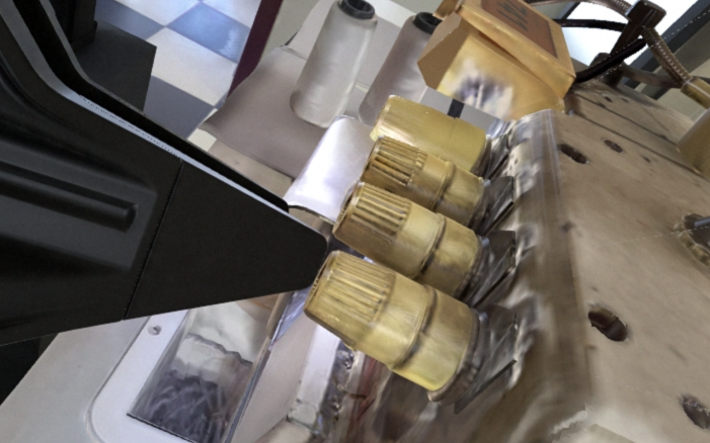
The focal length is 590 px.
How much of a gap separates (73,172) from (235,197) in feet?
0.08

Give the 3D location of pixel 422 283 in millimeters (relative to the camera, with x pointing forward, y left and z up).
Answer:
(158, -18, -17)

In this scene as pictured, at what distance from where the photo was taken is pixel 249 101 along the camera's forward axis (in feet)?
1.74

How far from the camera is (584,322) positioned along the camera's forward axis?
0.12 metres

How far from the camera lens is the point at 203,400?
36.0 centimetres

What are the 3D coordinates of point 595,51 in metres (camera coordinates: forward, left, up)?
(1.190, -0.477, 0.339)

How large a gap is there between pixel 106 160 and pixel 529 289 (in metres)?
0.10

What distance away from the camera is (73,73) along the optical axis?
0.412ft

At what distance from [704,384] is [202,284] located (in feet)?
0.33

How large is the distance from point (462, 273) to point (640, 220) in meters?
0.06

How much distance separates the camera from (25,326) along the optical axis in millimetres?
86

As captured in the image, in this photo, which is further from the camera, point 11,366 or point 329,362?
point 11,366

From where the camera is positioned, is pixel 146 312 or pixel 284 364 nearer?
pixel 146 312

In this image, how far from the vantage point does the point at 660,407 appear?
111 mm

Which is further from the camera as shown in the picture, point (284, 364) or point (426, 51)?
point (284, 364)

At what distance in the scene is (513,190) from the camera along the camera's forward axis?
17.7 cm

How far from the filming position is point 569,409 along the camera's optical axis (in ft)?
0.35
